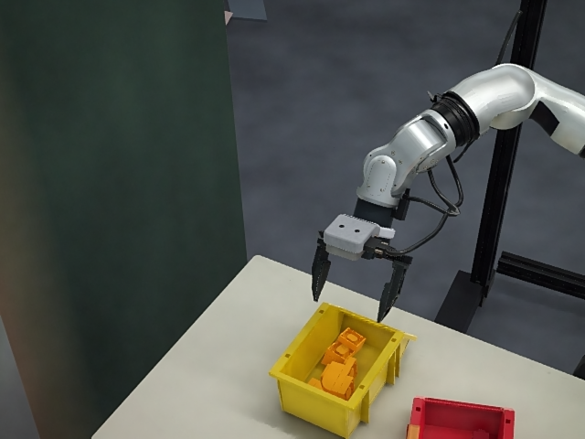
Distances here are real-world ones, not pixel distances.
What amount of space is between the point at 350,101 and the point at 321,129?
171mm

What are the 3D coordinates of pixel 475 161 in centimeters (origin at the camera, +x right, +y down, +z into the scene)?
(52.4, -16.6, 297.2)

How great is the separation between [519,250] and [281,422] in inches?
58.64

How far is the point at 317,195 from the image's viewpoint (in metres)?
2.885

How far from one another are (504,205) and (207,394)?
1102mm

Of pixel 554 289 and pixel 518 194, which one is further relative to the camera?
pixel 518 194

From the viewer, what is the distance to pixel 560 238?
271.5cm

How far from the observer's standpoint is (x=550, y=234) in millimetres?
2727

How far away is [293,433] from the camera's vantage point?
1.324 meters

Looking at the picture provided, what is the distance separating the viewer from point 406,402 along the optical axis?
53.28 inches

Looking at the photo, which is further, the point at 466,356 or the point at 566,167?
the point at 566,167

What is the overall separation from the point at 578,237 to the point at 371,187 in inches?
63.20

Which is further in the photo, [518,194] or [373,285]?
[518,194]

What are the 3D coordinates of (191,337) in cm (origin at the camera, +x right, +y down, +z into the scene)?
(-14.1, 16.5, 145.4)

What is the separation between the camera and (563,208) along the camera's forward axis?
2.805 meters

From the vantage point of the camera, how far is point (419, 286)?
2.600 m

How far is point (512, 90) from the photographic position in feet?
4.139
